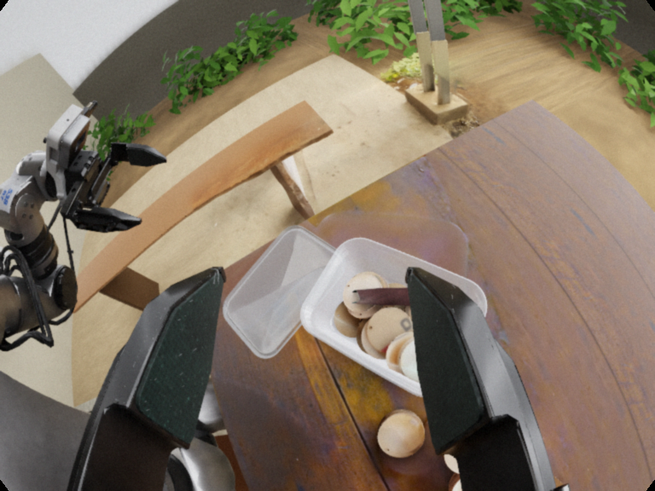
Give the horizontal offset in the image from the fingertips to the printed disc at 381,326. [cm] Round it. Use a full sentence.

The side-to-side move that centers the gripper on the printed disc at 381,326 is 6cm to the right.

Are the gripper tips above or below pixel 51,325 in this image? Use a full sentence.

The gripper tips appear above pixel 51,325 in the image.

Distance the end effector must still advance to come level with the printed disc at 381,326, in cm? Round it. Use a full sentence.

In the pointing direction, the distance still to close between the jaws and the printed disc at 381,326 is 11cm.

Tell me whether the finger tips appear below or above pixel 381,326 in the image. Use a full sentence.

The finger tips appear above pixel 381,326 in the image.

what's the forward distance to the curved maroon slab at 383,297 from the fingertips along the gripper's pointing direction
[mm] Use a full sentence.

The forward offset of the curved maroon slab at 383,297 from the gripper's fingertips along the gripper's pointing direction is 137mm.

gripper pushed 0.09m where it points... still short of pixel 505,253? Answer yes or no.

Yes

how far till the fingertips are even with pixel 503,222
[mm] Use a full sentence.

The forward distance from the fingertips along the approach axis to pixel 503,222 is 205mm.

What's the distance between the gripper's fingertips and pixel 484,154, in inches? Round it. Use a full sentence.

Measured at the fingertips, my distance to pixel 484,154 is 16in.

